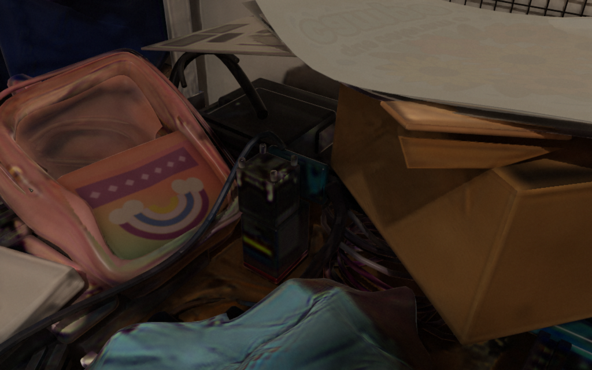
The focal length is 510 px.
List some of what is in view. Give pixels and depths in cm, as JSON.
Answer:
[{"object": "thin flat rectangular panel", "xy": [232, 40], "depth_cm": 31.9}]

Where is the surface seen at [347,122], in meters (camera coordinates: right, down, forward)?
(0.038, -0.046, 0.376)

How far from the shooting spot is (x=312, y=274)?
37.8 centimetres

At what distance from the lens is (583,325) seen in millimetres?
329

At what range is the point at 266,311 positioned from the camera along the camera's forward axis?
309 mm

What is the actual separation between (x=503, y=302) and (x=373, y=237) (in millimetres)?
156

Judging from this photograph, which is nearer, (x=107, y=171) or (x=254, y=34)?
(x=254, y=34)

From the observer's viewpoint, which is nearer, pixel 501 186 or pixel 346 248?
pixel 501 186

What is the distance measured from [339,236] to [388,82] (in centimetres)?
18.4

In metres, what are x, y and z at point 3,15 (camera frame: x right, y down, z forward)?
(-0.280, -0.162, 0.487)

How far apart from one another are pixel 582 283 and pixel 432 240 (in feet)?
0.261

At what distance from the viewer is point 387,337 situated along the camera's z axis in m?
0.281

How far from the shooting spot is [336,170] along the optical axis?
0.407m

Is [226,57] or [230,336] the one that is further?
[226,57]

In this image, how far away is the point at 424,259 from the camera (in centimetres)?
29.4

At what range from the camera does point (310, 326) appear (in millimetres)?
263

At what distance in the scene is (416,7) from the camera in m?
0.364

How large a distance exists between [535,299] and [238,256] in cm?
28.7
